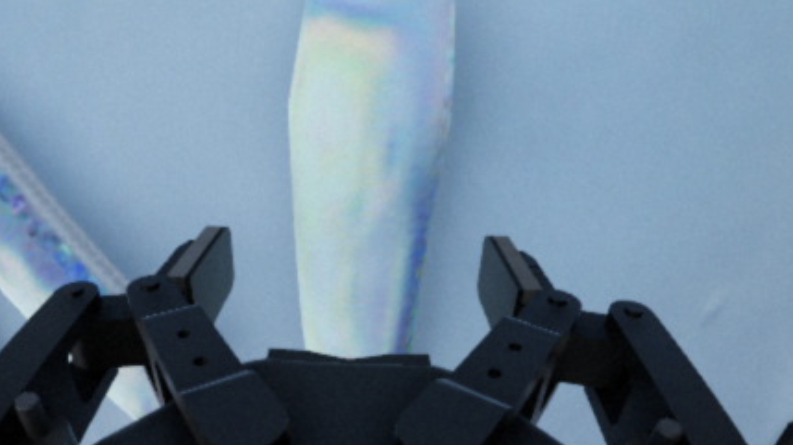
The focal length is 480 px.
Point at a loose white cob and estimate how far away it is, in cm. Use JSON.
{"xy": [352, 137], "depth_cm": 12.8}
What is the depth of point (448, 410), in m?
0.061
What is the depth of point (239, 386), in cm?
6.5
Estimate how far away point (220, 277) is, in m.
0.138
